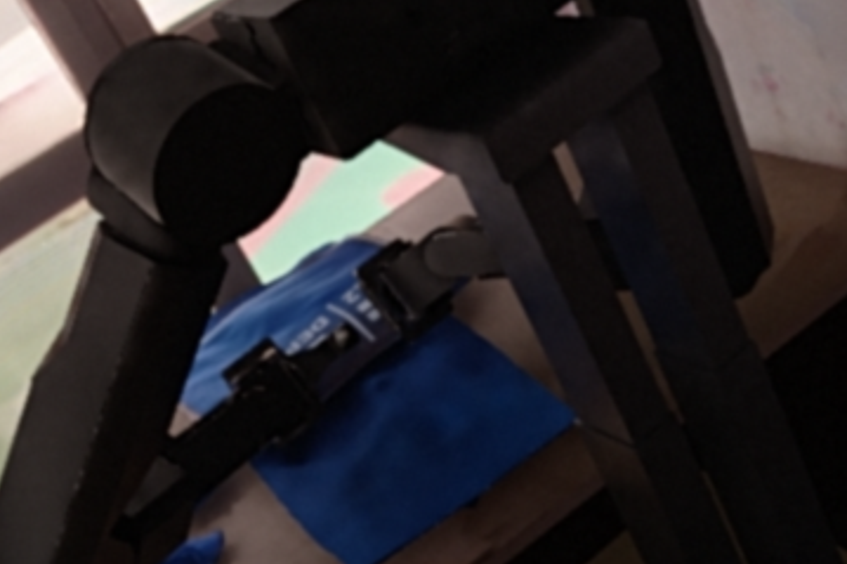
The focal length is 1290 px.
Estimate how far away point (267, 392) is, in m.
1.204
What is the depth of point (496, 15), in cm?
94.5
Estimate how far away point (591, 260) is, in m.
0.924
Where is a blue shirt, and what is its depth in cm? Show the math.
Position in the image: (409, 440)
Edges: (305, 530), (511, 360)
Span in pixels = sqrt((511 - 305)**2 + (530 - 360)**2) = 267 px
Real span ~ 28.4 cm
Depth = focal length * real span / span in pixels = 1290 * 28.4 / 267 = 137.2 cm
